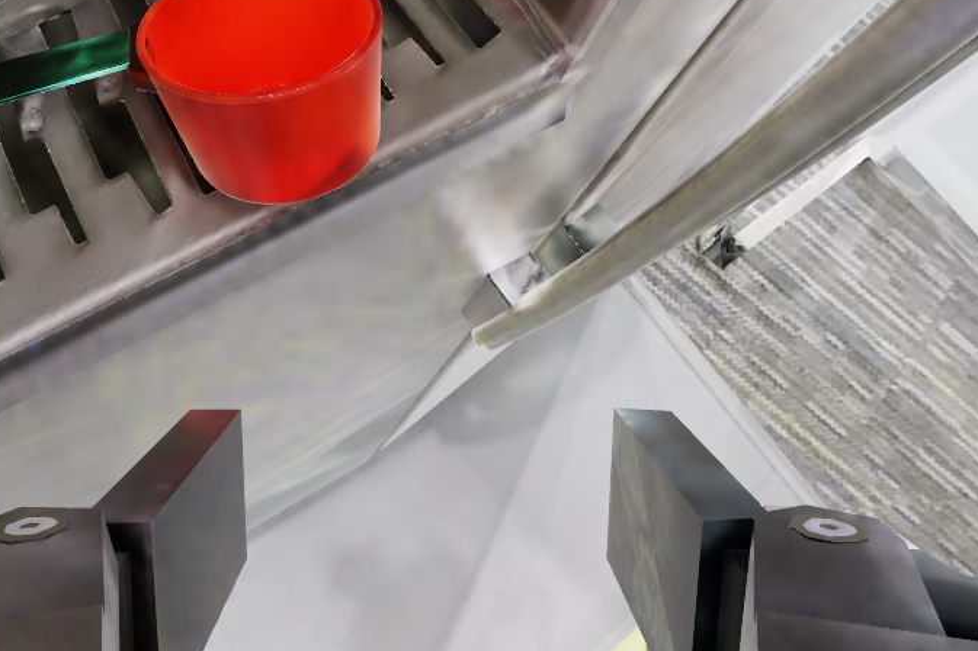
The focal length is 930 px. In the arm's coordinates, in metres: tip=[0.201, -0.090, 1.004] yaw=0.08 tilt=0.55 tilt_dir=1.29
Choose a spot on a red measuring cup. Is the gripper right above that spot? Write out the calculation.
Red measuring cup: pixel (282, 99)
Where the gripper would land: (240, 611)
Offset right in the image ≈ -0.019 m (measured in the arm's xy plane; from this camera angle, the point appears right of the landing spot)
Offset up in the image ≈ 0.094 m
Image right, in the arm's axes = (cos(yaw), sin(yaw)) = (cos(0.08), sin(0.08)) = (0.997, 0.080)
Image up, in the arm's axes = (-sin(yaw), cos(yaw)) = (-0.080, 0.997)
Move = offset right × image right + offset up × image up = -0.019 × (0.997, 0.080) + 0.094 × (-0.080, 0.997) = (-0.026, 0.092) m
Goal = tip + move = (0.201, -0.090) + (-0.026, 0.092) = (0.175, 0.002) m
Distance to move = √((-0.026)² + 0.092²) = 0.096 m
Lined up (within 0.02 m)? 0.096 ≥ 0.02, so no
